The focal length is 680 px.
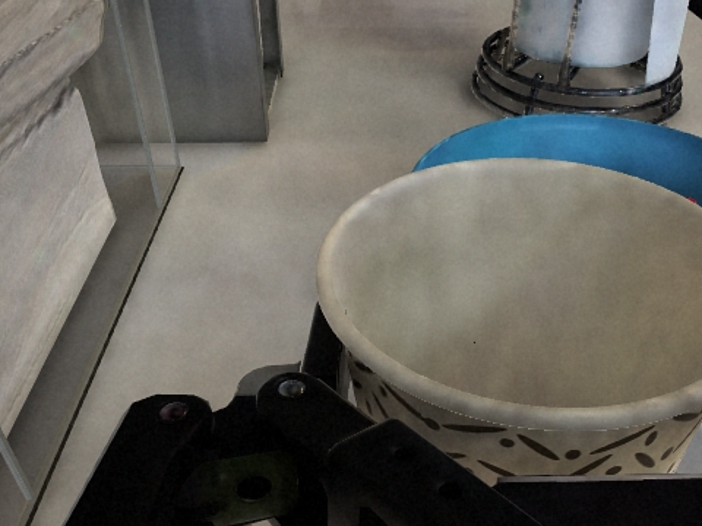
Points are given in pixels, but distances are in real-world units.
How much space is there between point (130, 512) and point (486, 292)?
0.123 metres

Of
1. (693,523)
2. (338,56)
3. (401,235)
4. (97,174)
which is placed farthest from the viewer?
(338,56)

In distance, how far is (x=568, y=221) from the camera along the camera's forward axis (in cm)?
17.3

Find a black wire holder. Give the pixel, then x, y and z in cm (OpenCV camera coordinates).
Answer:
[667, 85], at (23.4, -13.1, 49.0)

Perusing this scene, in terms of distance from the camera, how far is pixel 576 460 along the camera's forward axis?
0.112m

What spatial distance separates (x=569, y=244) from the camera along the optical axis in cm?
17.5

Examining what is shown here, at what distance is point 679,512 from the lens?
8.7cm

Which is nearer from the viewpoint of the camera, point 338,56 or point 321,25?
point 338,56

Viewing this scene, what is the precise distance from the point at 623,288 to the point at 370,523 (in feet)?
0.350

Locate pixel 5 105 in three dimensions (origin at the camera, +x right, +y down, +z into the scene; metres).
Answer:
(-0.132, -0.060, 0.265)

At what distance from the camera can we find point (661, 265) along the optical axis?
0.517 feet

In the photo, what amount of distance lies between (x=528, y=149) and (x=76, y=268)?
0.245 meters

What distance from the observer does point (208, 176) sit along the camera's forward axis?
450 millimetres

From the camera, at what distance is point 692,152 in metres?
0.341

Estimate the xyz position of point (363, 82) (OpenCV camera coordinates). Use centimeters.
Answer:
(1.1, -15.3, 57.3)

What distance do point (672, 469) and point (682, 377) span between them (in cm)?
2.9

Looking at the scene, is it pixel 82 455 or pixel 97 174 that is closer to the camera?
pixel 82 455

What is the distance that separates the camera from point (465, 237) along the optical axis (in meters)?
0.179
